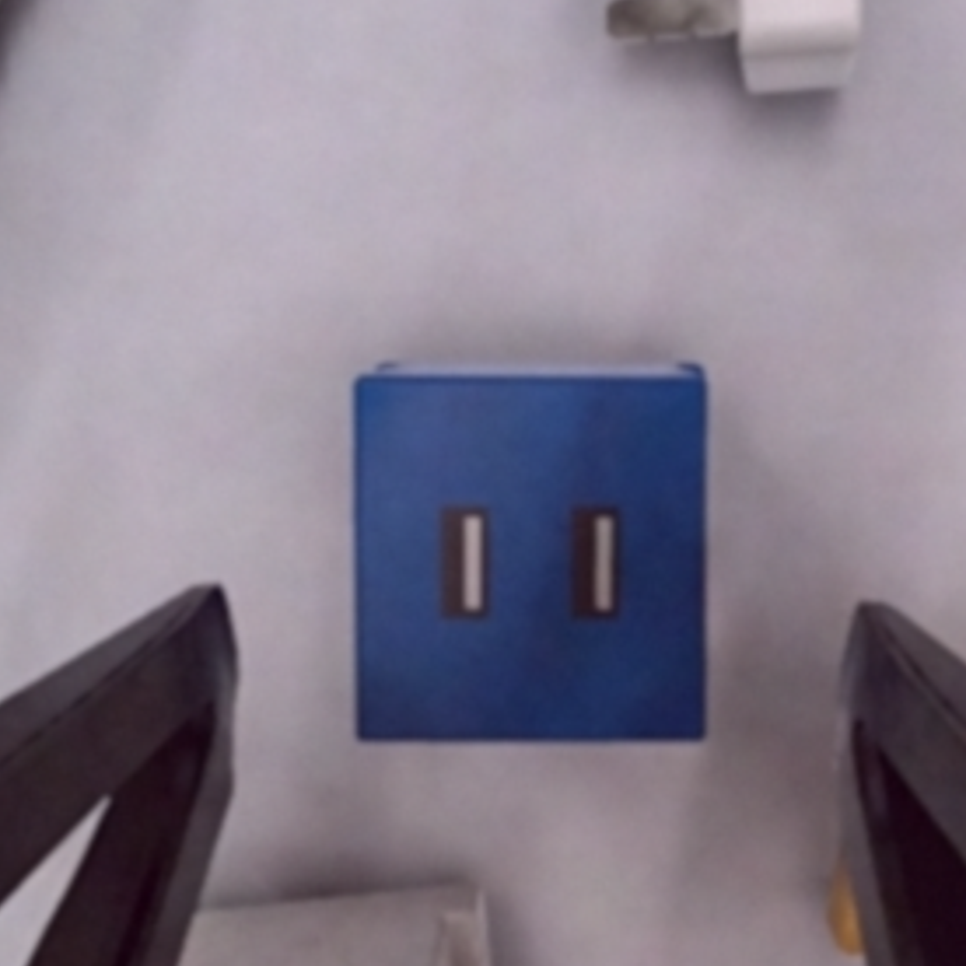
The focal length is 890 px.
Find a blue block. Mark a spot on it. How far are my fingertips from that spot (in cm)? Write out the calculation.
Where the fingertips would meet: at (532, 647), depth: about 9.7 cm
Blue block: at (547, 533), depth: about 10.8 cm
Forward = object depth - fingertip depth = 10.8 - 9.7 = 1.1 cm
Right of the fingertips: about 0.1 cm
Down from the fingertips: about -1.0 cm
Total distance = sqrt(forward^2 + right^2 + down^2) = sqrt(1.1^2 + 0.1^2 + (-1.0)^2) = 1.5 cm
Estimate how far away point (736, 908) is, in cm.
15.7
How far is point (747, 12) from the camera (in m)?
0.117
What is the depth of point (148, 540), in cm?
15.4
